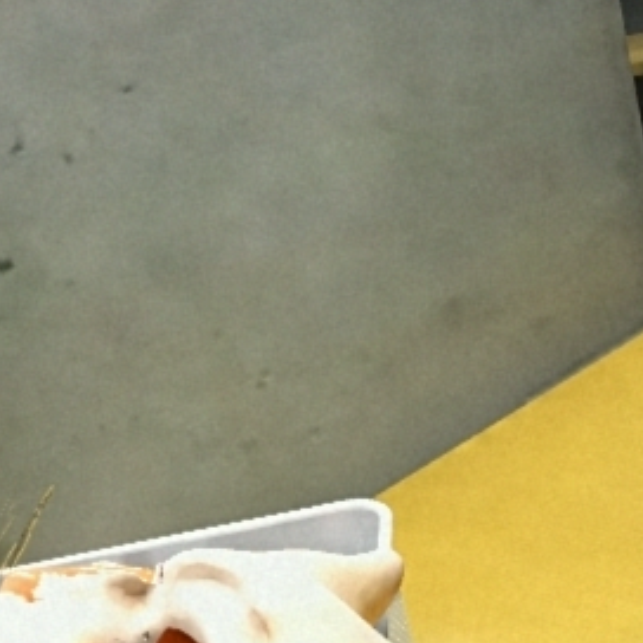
pixel (x=221, y=322) depth estimate (inches) = 34
which farther pixel (x=620, y=573) or pixel (x=237, y=336) = pixel (x=237, y=336)
measured depth of pixel (x=407, y=10) (inches) = 38
